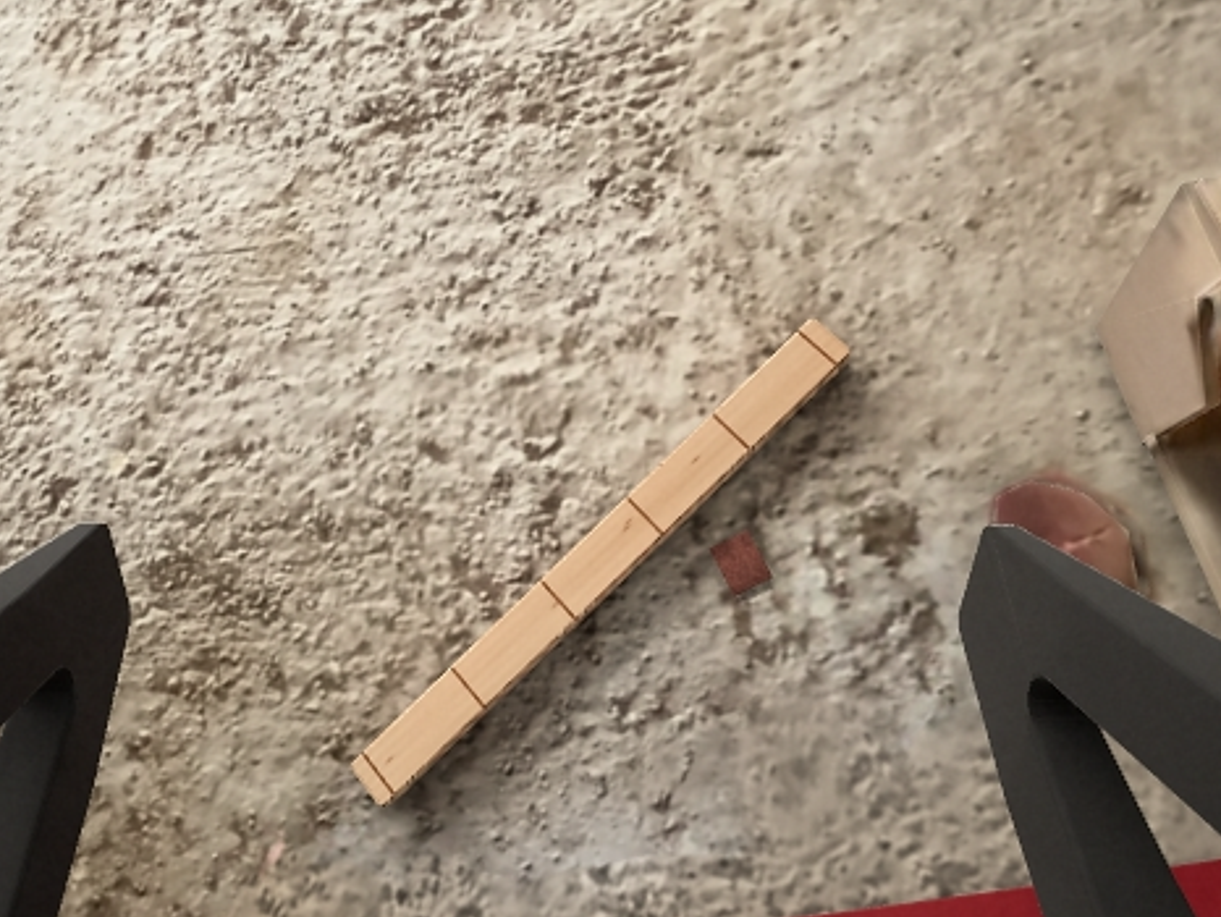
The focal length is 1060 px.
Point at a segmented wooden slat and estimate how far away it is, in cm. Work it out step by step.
Pixel: (609, 541)
Edge pixels: (367, 788), (834, 335)
Size in pixels = √((834 − 367)² + (788 − 335)²) = 651 px
Physical size ≈ 42.0 cm
Depth = focal length × physical size / size in pixels = 1060 × 42.0 / 651 = 68.4 cm
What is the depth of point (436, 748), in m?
0.678
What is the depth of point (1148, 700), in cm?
7.9
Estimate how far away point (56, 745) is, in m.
0.099
